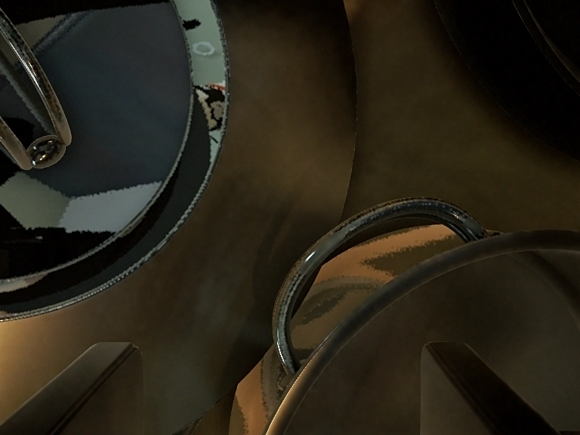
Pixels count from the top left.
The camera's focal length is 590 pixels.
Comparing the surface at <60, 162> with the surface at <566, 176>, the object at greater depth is the surface at <566, 176>.
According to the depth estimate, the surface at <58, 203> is 7 inches from the camera.
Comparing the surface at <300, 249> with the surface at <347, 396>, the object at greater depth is the surface at <347, 396>.
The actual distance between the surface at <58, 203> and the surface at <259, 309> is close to 3 inches.
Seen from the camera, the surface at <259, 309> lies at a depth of 9 inches.
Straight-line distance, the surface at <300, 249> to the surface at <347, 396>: 4 inches.
